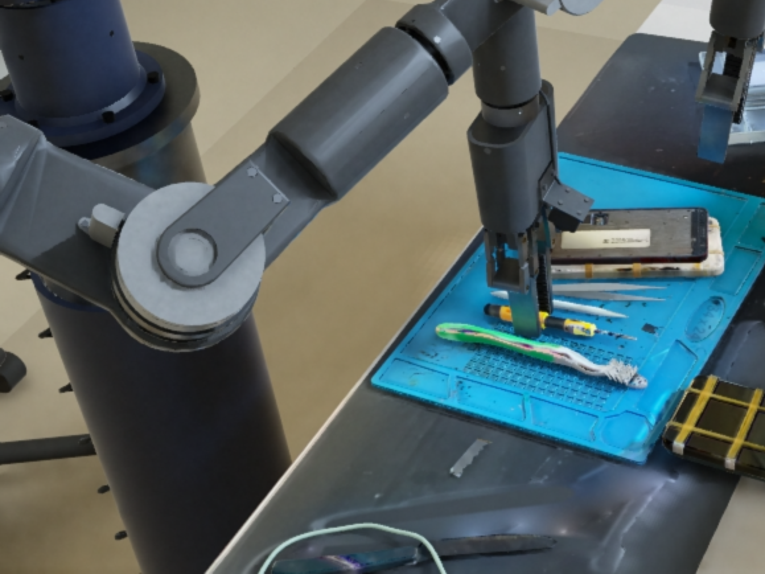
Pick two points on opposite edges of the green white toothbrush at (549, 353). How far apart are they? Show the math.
Physical span ≈ 17.7 cm
Endpoints: (439, 325), (645, 378)
Apparent span = sqrt((645 - 439)^2 + (378 - 325)^2) = 213 px
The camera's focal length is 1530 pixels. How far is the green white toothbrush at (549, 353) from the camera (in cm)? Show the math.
Distance from the camera = focal length * physical span / apparent span = 1530 * 17.7 / 213 = 127.1 cm
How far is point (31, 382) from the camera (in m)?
2.411
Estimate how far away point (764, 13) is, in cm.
108.3
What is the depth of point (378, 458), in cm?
115.3
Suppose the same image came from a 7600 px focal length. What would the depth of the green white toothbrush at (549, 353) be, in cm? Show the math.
Distance from the camera = focal length * physical span / apparent span = 7600 * 17.7 / 213 = 631.5 cm
